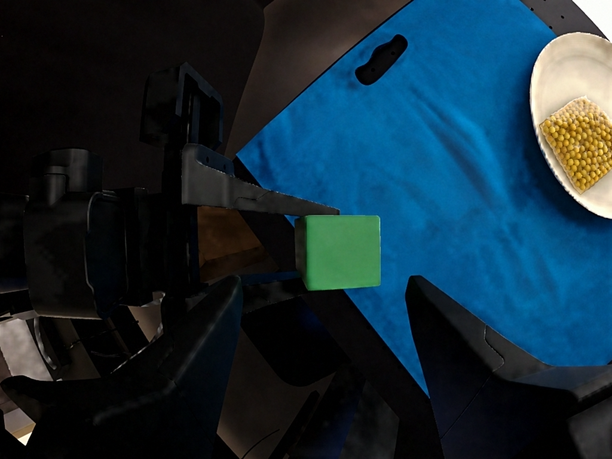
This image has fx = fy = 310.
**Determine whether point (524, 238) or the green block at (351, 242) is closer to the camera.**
The green block at (351, 242)

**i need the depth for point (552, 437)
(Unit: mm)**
35 millimeters

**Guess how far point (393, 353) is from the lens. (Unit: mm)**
307 millimeters

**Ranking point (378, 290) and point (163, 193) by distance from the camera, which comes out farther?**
Point (378, 290)

